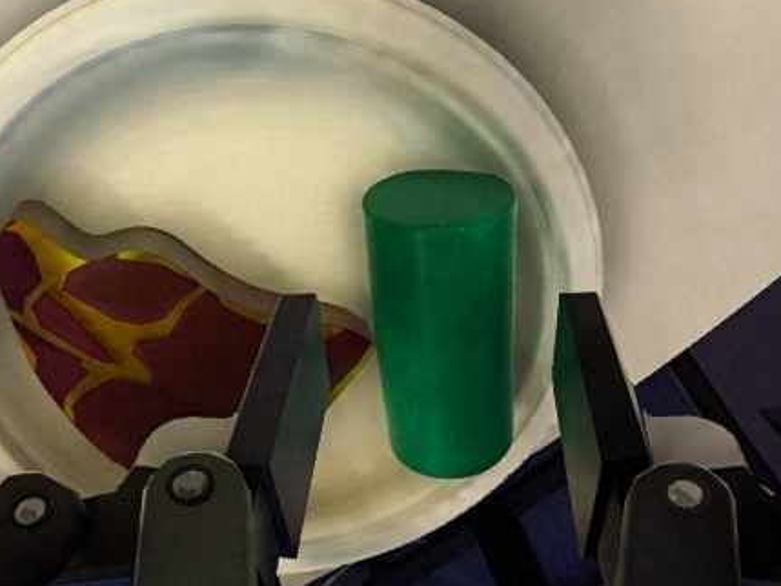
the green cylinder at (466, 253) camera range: 11.4 cm.
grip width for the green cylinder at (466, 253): 2.7 cm.
